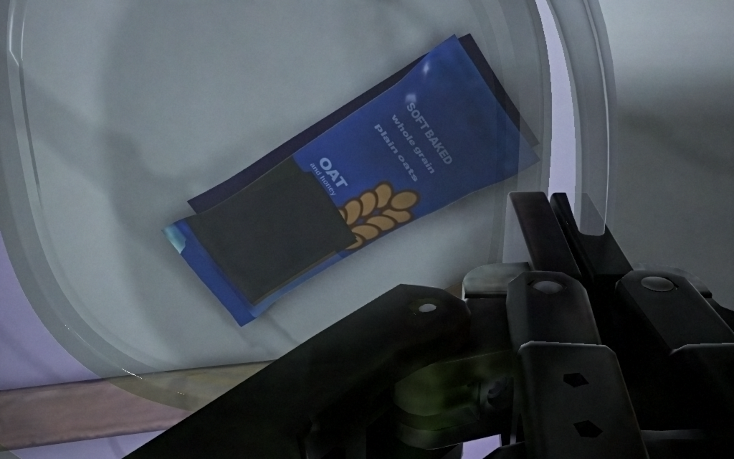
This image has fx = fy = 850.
The z-distance from the camera to the spot at column 659, row 150 is 27.5 cm.
The range from the camera to the spot at column 621, row 388 is 9.5 cm.
The spot at column 421, row 355 is at a depth of 11.4 cm.
